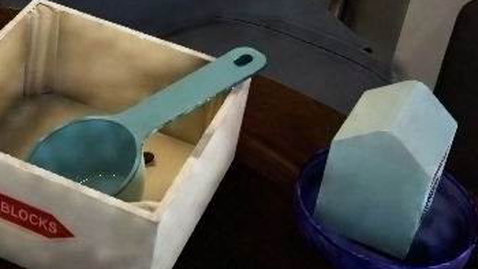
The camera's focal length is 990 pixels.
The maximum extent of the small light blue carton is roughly 8.8 cm.
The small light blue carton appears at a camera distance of 48.2 cm.
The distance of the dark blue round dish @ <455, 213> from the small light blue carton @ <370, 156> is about 8.8 cm.
